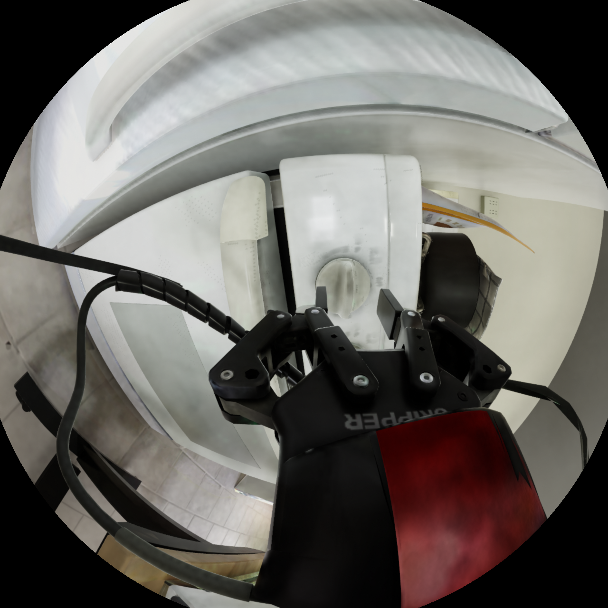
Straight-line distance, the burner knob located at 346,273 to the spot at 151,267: 257 mm.
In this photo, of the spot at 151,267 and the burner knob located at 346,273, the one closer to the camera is the burner knob located at 346,273.
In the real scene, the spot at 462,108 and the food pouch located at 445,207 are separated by 136 mm, point to point.
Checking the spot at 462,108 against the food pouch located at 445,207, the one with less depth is the spot at 462,108.
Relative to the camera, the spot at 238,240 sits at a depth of 167 mm.
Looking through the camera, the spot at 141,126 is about 106 mm away.
